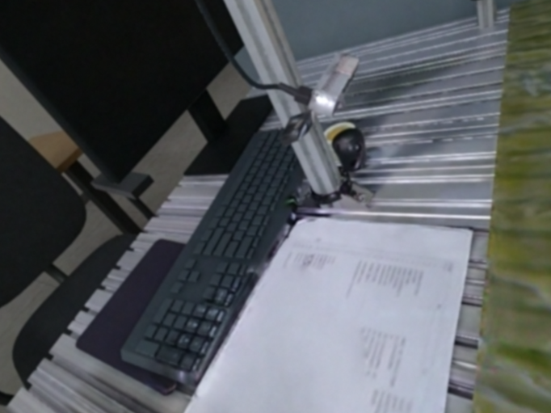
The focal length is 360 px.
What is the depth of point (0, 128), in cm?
104.2
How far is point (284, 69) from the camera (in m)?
0.367
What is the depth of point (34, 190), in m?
1.097
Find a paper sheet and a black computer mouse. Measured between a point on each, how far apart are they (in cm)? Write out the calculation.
Paper sheet: at (330, 325), depth ≈ 36.3 cm
Black computer mouse: at (353, 142), depth ≈ 48.7 cm
Difference across the image ≈ 20.8 cm
Depth difference = 48.7 − 36.3 = 12.4 cm
Distance = √(difference across the image² + depth difference²) = √(20.8² + 12.4²) = 24.2 cm
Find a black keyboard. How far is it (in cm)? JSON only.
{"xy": [169, 351], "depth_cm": 40.9}
